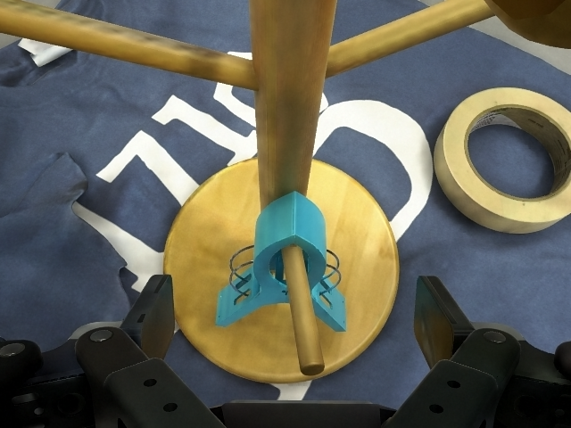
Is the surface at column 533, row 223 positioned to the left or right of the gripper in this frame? Right.
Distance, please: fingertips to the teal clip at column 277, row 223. 1.8 inches.
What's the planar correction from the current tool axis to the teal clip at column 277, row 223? 0.3 inches to the left, 0.4 inches up.
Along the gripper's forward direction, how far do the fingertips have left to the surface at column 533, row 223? 6.8 inches.
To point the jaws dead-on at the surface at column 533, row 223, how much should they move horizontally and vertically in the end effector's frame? 6.7 inches to the right, 1.2 inches down.
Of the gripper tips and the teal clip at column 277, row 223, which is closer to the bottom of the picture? The gripper tips.
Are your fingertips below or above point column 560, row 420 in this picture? Above.
